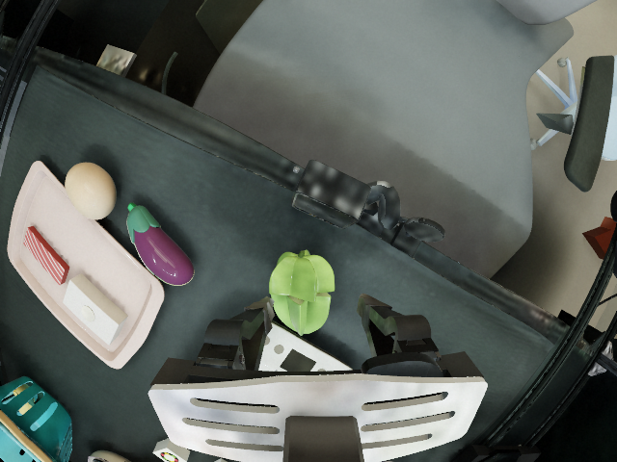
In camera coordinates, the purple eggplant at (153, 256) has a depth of 207 millimetres.
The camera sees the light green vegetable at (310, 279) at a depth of 202 millimetres.
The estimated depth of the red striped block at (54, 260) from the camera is 222 millimetres.
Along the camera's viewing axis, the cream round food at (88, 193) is 184 millimetres out.
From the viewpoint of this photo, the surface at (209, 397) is 96 millimetres away.
